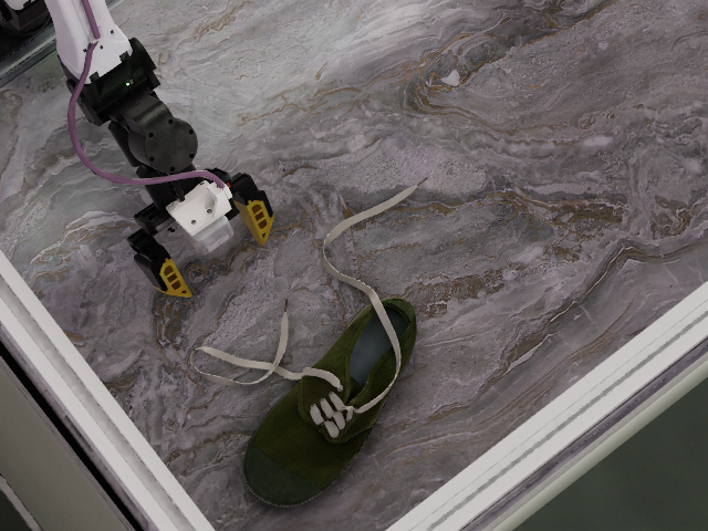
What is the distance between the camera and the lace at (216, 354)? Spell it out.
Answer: nine feet
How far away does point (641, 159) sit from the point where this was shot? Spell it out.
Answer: nine feet
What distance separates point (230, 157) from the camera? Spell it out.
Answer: nine feet
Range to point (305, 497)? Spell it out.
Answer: nine feet
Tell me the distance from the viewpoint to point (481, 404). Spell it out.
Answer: nine feet
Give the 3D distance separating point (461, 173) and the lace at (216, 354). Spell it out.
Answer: one foot
